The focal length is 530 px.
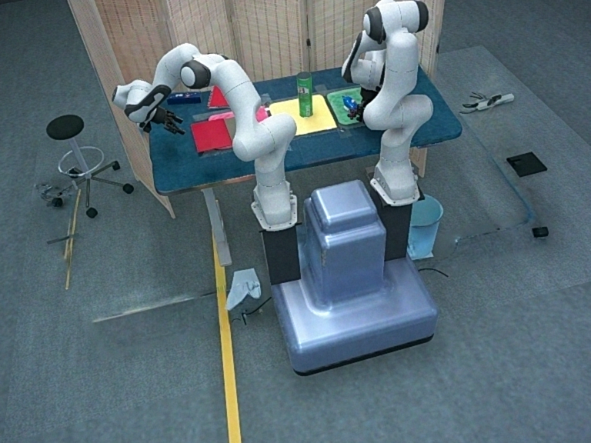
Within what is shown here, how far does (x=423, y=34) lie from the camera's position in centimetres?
274.2

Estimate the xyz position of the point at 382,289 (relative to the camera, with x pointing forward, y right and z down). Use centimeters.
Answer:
(234.5, 38.3, 29.9)

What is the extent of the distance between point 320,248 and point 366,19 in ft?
2.782

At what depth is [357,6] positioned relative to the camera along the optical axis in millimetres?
2926

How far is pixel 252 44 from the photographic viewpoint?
3038 mm

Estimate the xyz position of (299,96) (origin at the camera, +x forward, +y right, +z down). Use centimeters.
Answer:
(247.6, 2.0, -57.9)

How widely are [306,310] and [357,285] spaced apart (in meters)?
0.246

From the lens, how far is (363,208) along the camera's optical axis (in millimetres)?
2070

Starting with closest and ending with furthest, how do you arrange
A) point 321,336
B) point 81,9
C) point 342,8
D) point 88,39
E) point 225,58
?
point 225,58 < point 321,336 < point 81,9 < point 88,39 < point 342,8

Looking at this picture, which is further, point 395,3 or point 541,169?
point 541,169

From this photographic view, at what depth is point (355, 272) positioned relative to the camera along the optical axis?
2.219 metres

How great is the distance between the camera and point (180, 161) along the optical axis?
2.396m

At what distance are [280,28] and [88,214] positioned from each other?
5.146 feet

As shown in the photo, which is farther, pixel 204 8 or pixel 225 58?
pixel 204 8

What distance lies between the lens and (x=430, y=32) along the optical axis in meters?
2.685

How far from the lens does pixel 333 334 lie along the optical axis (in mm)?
2233

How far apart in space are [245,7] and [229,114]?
699mm
